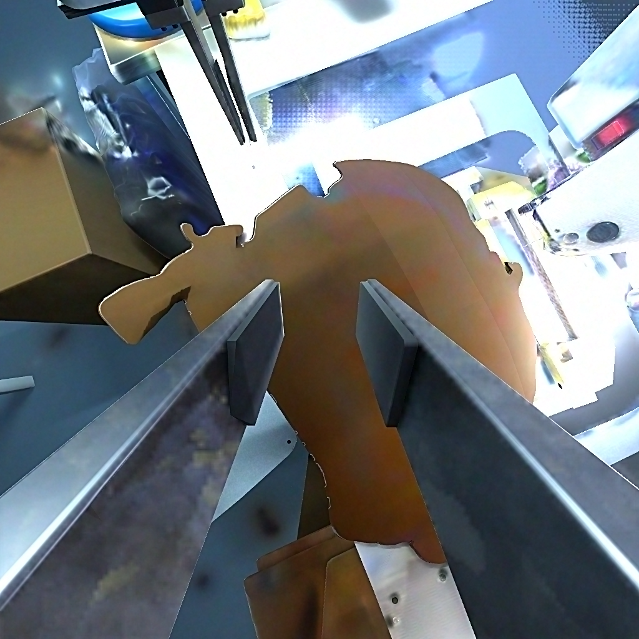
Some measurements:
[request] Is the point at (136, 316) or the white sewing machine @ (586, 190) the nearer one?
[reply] The white sewing machine @ (586, 190).
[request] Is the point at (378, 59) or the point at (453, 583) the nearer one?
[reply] The point at (453, 583).
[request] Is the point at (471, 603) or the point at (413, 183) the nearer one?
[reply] The point at (471, 603).
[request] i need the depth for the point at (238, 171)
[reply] 313 millimeters.
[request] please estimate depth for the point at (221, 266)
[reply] 278 millimeters.
